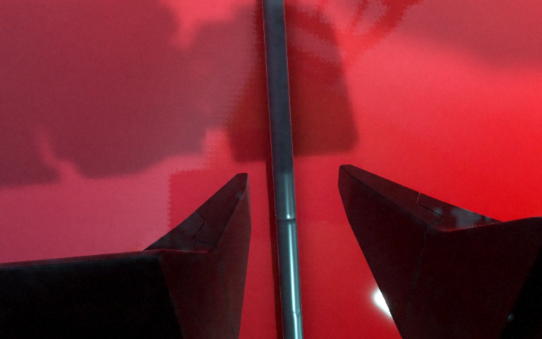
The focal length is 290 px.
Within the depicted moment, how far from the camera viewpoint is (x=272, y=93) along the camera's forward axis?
0.143 metres

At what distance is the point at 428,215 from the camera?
0.064 metres

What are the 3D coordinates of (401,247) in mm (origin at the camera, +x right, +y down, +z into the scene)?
(32, 19, 71)

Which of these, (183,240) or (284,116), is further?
(284,116)

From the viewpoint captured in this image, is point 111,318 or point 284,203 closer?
point 111,318

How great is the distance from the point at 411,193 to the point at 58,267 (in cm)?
7.6

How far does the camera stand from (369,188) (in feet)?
0.273

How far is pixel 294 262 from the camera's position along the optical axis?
0.148m

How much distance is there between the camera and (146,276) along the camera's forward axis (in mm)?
36

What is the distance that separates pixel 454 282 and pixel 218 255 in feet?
0.152

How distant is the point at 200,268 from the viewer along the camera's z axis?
0.050 m

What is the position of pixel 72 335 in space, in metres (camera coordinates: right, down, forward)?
(-0.028, 0.023, 0.041)

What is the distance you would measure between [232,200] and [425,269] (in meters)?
0.050

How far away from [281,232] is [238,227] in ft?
0.229

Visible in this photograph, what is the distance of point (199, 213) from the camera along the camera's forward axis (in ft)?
0.244

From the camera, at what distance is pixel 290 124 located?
14.6 centimetres

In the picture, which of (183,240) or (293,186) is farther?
(293,186)
